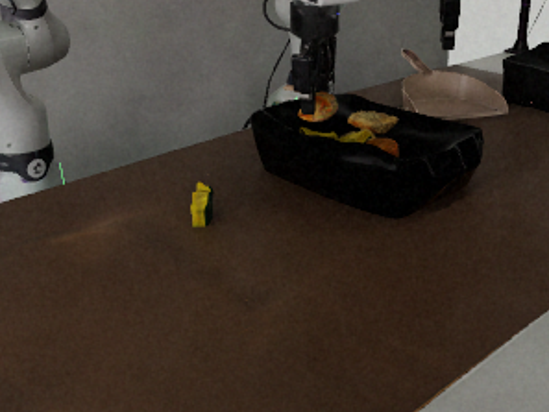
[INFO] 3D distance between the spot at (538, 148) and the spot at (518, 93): 0.30 metres
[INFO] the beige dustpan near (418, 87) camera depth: 1.72 metres
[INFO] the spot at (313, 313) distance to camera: 0.94 metres
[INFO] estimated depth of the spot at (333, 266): 1.04 metres
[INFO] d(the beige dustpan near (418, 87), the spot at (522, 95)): 0.24 metres
